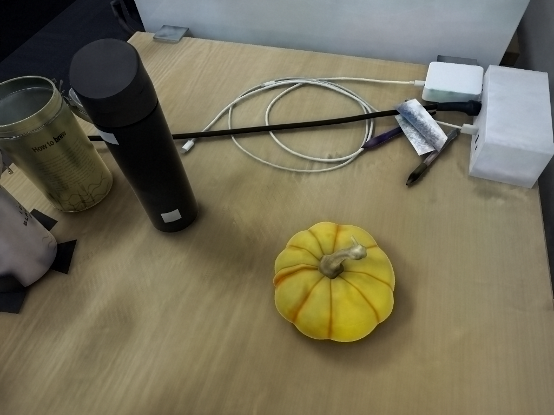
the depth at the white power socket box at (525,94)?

507 mm

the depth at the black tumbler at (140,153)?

360 mm

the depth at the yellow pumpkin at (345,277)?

358 mm

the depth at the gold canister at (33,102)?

461 mm

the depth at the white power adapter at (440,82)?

571 mm

